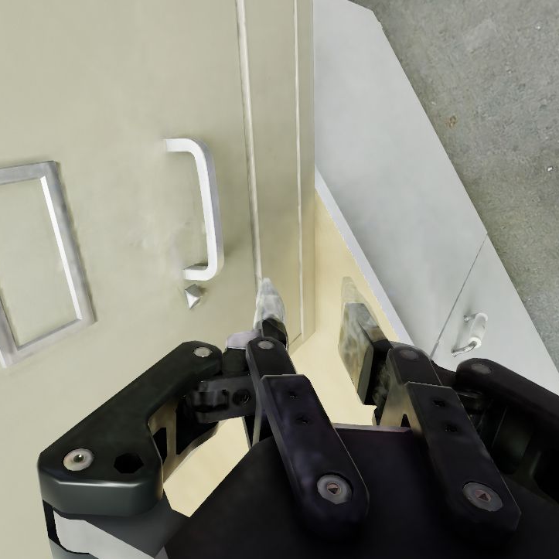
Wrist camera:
Camera distance of point (126, 141)? Tell me briefly.
The camera is 24.7 cm from point (126, 141).
camera to point (69, 202) distance pls
Tell me briefly.
21.6 cm or so.
What's the z-distance of point (138, 380) from the camera? Tell me briefly.
About 10.0 cm from the camera.
So which is further, point (33, 270) or point (267, 142)? Tell me briefly.
Point (267, 142).
Along the viewing direction, how far away is point (298, 339)? Tell me briefly.
The depth is 49.3 cm.
